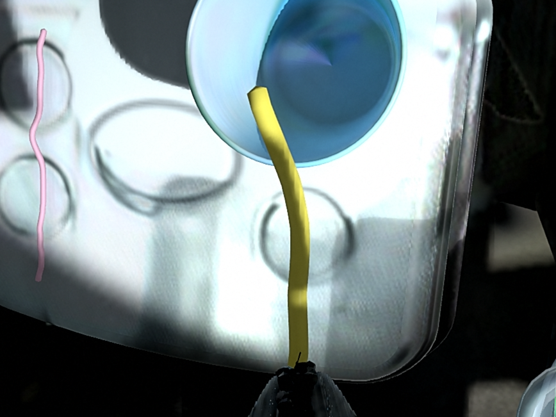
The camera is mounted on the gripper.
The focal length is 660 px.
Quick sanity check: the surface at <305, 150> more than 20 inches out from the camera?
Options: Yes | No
No

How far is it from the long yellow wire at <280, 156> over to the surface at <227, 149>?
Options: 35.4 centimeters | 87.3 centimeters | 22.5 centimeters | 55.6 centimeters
22.5 centimeters

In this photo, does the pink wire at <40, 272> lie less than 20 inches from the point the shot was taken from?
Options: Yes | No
Yes

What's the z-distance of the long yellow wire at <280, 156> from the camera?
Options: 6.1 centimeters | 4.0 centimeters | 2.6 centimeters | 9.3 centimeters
9.3 centimeters

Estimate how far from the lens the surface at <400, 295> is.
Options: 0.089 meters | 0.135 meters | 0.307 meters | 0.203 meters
0.307 meters

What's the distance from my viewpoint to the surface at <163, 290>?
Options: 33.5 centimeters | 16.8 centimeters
33.5 centimeters

